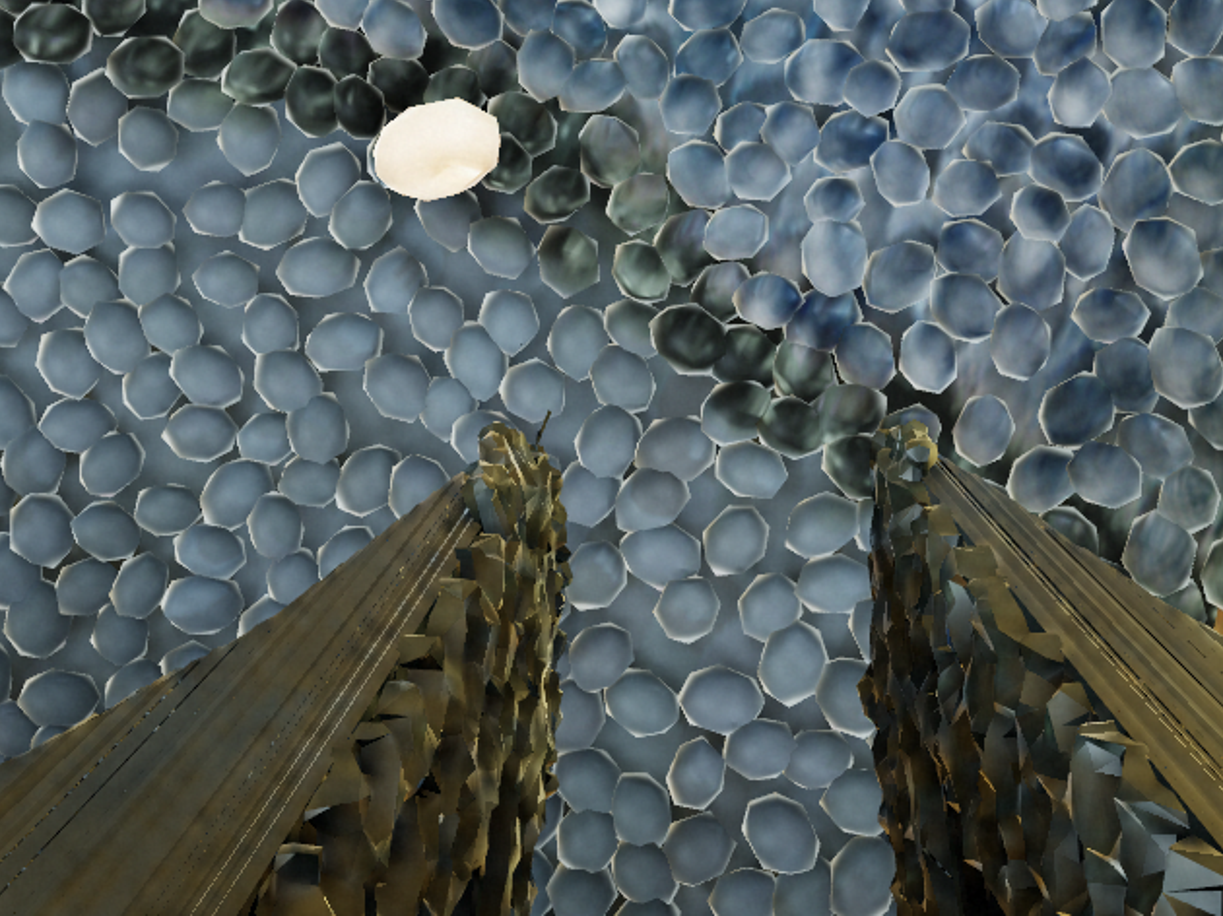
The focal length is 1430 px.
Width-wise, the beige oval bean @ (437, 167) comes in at 0.6 in.
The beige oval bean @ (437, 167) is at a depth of 6.6 in.
